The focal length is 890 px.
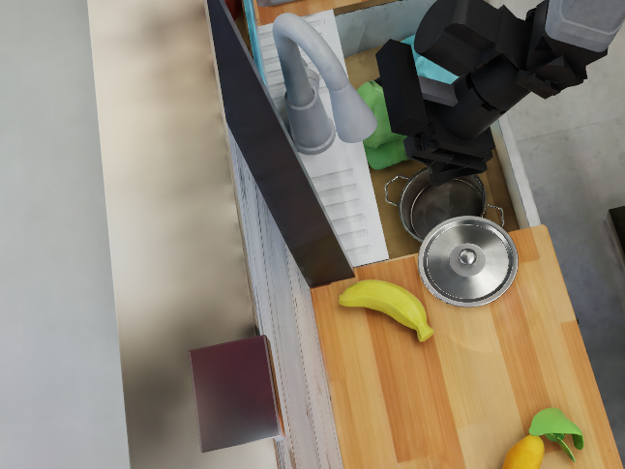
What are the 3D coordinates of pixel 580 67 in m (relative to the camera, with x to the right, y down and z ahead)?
(0.230, -0.144, 0.760)

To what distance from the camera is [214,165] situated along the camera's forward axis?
0.42m

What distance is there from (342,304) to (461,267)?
12.3 centimetres

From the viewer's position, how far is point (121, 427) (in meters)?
1.47

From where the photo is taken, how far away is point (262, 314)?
600 mm

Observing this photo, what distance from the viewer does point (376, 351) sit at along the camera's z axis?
0.86 meters

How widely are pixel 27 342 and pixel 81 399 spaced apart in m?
0.15

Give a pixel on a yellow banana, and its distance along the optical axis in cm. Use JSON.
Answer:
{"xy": [406, 313], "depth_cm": 83.9}

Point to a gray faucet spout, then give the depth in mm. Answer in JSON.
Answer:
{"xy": [348, 114], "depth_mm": 788}

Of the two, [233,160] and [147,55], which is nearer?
[147,55]

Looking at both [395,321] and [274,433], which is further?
[395,321]

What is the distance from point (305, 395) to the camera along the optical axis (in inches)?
28.05

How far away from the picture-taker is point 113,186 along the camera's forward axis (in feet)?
1.39

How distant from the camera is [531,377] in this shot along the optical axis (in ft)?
2.69

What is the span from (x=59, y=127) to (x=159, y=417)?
4.803 ft

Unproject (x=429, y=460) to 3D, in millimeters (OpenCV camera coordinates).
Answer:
(107, 207, 804)

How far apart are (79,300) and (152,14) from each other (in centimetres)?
118.8

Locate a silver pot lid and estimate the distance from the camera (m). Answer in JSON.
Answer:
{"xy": [458, 262], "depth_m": 0.876}

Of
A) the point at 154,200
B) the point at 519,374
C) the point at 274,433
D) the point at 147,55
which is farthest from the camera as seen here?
the point at 519,374

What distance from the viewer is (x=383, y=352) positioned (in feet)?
2.81
